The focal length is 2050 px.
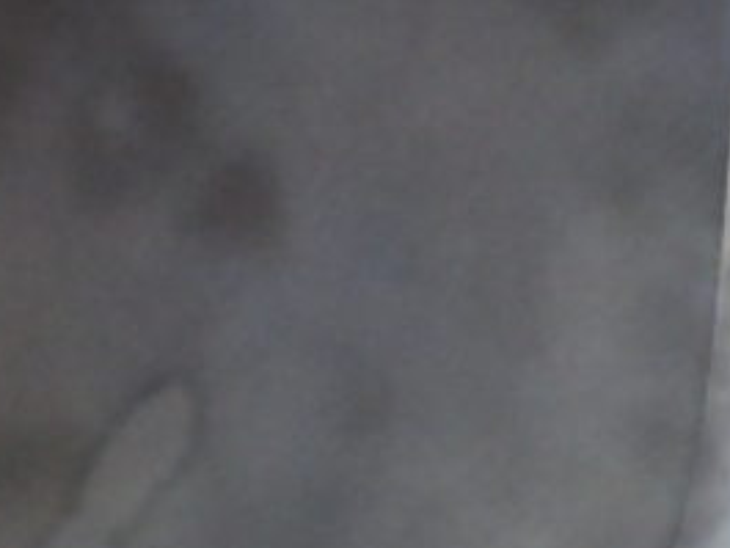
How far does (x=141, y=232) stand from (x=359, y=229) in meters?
0.017

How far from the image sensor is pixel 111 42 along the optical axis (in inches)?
6.31

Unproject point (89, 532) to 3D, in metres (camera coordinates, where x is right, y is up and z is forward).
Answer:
(-0.022, -0.021, 0.165)

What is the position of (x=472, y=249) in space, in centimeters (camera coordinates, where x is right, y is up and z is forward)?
(0.9, 0.2, 16.6)

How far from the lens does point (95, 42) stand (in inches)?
6.30

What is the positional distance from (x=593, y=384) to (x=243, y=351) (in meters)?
0.029

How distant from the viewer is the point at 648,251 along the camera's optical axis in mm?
168

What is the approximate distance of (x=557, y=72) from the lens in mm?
165

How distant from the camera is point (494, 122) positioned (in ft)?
0.541

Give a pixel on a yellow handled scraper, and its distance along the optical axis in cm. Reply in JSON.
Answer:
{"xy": [362, 411], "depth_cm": 16.6}

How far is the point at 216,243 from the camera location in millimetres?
163

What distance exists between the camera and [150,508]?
0.165m

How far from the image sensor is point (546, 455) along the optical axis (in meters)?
0.169

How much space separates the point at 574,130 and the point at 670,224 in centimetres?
1.1
